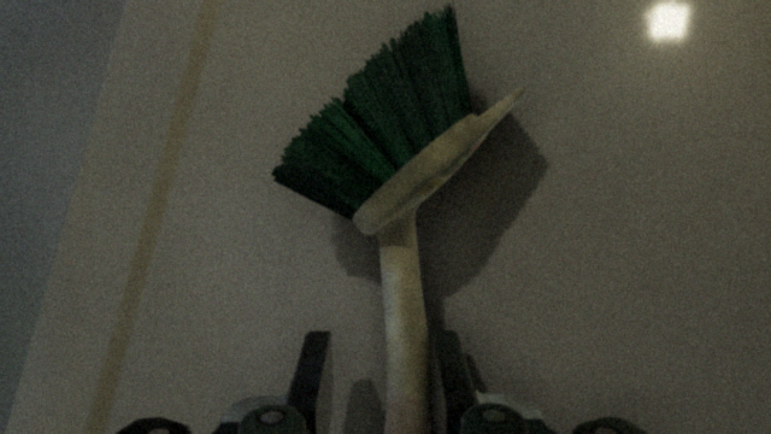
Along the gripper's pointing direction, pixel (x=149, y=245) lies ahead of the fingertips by 65 mm.
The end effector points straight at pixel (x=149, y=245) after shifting 81 mm to the left and 13 mm up.
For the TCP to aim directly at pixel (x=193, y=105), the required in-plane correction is 67 mm to the left and 60 mm up.
